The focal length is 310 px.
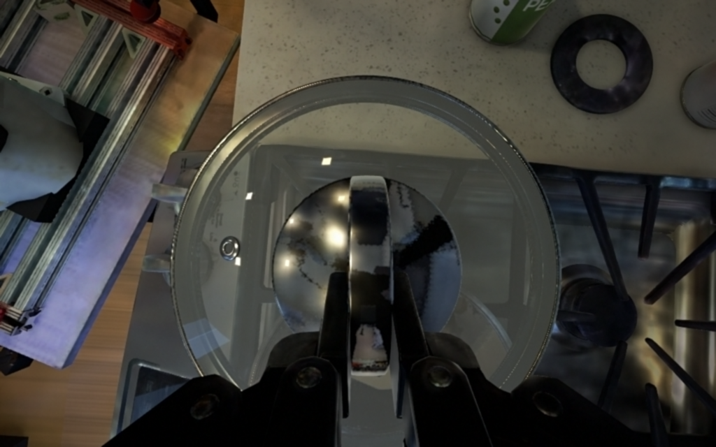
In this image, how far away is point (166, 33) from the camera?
0.487 m

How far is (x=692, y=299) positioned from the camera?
371 mm

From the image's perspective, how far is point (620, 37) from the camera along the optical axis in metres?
0.357

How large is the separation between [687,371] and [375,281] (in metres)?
0.501

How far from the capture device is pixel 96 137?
45.5cm

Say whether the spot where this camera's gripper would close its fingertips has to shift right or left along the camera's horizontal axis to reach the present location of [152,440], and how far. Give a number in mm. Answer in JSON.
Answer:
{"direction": "left", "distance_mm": 37}

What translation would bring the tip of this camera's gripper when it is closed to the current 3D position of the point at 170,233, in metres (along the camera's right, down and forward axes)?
(-0.202, -0.015, 0.224)

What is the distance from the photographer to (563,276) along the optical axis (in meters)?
0.367

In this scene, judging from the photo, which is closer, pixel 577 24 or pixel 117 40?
pixel 577 24

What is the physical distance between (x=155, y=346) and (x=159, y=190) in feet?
0.539

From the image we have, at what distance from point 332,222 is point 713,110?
18.16 inches

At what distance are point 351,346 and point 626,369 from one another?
0.447 m

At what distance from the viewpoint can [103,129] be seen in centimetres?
46.0

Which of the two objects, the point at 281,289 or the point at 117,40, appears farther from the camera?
the point at 117,40

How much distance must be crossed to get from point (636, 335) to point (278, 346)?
46.8 cm

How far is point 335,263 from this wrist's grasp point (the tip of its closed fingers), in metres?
0.018

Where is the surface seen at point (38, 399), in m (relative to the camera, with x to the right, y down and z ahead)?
(-1.198, 0.660, 1.178)

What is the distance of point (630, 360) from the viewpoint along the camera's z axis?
370 mm

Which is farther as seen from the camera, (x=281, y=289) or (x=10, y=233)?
(x=10, y=233)

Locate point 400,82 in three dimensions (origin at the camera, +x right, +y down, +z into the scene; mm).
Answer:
(19, -65, 144)

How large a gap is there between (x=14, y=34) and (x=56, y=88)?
0.131m

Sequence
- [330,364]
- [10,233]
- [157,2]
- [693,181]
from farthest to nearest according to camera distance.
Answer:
1. [10,233]
2. [157,2]
3. [693,181]
4. [330,364]

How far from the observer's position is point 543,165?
314 mm

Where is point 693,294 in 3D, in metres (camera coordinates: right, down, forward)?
(0.396, 0.084, 0.370)

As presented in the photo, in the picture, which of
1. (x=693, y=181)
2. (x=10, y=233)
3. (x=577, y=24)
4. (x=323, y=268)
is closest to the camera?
(x=323, y=268)

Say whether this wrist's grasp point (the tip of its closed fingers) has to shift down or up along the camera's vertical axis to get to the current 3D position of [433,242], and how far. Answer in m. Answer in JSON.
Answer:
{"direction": "up", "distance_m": 0.019}

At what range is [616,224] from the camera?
37.7 centimetres
